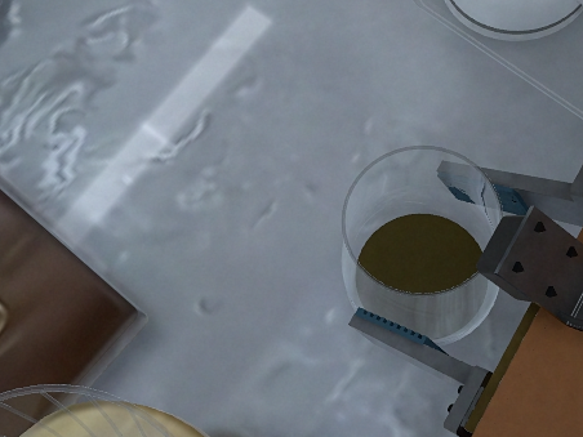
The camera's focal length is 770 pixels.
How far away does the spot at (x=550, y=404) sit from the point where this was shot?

257 millimeters

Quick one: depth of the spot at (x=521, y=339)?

280 millimeters

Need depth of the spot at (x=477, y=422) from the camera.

274 millimeters

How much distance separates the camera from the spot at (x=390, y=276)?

387 millimeters

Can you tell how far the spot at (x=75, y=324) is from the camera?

430 millimeters

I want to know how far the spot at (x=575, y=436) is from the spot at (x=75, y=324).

282 millimeters

